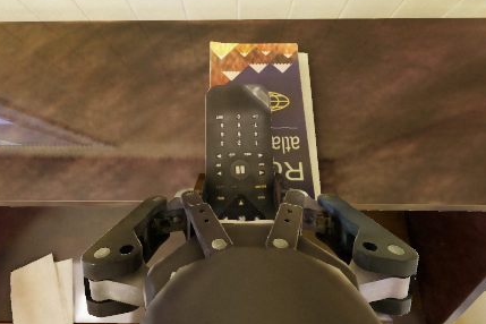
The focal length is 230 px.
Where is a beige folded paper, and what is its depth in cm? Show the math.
Pixel: (52, 284)
Endpoints: (11, 301), (72, 299)
Size in the image = sqrt((72 - 11)**2 + (301 - 299)**2) = 61 px
Actual size ~ 11.6 cm
Depth = focal length * actual size / size in the image = 230 * 11.6 / 61 = 43.7 cm
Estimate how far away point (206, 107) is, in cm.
19.7
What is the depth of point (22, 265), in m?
0.496
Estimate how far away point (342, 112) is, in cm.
31.1
